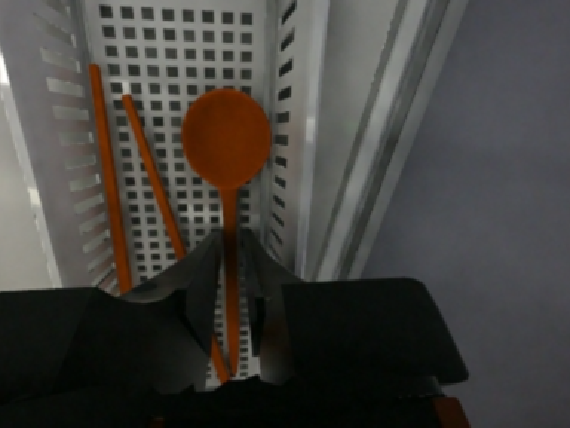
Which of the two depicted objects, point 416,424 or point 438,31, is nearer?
point 416,424

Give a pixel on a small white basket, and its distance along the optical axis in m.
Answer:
(14,34), 0.075 m

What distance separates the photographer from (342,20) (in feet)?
0.435

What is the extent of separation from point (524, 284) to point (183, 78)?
172mm

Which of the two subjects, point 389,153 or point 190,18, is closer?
point 190,18

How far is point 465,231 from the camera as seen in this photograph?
15.2 cm

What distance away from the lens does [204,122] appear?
12.2 centimetres

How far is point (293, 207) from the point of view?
11.6cm

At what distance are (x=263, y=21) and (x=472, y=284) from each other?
159 mm

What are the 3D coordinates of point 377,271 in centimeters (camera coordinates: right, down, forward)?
(6.7, 4.3, 21.1)

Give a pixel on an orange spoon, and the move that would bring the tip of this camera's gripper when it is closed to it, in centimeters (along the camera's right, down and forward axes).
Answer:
(235,144), offset (0.5, -3.9, -0.7)

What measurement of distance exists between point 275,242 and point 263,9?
0.358ft

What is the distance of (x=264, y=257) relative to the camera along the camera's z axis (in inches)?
4.00

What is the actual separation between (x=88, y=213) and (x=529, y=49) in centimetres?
22.0

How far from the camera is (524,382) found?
0.117 metres

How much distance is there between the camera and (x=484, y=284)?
138mm

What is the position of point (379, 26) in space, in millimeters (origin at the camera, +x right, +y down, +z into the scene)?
(44, -92, 137)

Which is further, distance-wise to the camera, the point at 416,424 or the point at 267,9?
the point at 267,9

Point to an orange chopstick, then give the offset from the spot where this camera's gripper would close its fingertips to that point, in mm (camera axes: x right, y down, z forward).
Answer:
(131, 115), offset (-40, -50, -26)

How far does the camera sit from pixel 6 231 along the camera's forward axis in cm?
12.7
